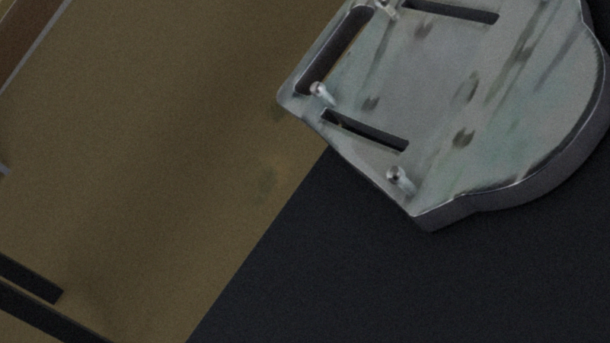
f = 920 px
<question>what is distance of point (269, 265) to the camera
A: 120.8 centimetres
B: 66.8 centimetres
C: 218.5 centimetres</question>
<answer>B</answer>
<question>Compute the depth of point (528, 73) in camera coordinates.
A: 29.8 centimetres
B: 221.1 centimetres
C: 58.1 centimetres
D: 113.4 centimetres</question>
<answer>C</answer>
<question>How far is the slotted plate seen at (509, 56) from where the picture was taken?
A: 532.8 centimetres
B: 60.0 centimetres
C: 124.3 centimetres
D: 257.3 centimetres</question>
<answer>B</answer>
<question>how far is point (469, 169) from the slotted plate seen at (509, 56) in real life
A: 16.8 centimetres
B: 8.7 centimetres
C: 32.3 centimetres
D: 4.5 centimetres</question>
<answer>B</answer>
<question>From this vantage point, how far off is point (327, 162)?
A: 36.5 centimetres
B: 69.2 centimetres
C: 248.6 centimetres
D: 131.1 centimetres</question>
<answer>B</answer>
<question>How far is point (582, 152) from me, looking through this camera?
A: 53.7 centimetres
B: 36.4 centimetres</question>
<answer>A</answer>
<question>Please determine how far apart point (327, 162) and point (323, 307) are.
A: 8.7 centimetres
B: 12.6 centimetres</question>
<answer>B</answer>
